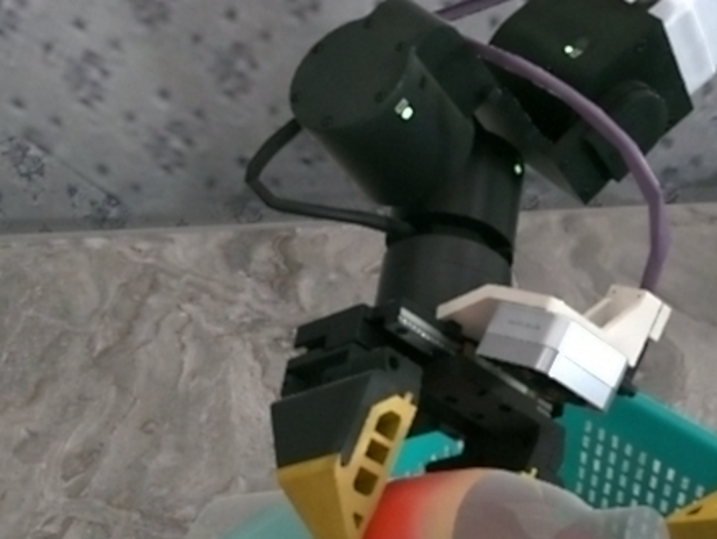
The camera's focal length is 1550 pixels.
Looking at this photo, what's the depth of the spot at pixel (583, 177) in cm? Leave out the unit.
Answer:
67
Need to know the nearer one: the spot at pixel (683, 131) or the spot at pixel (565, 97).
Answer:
spot at pixel (565, 97)
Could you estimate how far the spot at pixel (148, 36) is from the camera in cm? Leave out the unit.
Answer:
120
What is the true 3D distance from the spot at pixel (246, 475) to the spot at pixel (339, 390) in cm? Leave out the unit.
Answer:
40
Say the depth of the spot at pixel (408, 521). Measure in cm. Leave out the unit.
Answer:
57
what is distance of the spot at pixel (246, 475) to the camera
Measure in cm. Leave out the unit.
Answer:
97
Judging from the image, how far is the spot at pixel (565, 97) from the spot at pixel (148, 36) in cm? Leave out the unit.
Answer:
66
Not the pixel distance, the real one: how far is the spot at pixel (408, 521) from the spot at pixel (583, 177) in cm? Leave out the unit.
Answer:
18
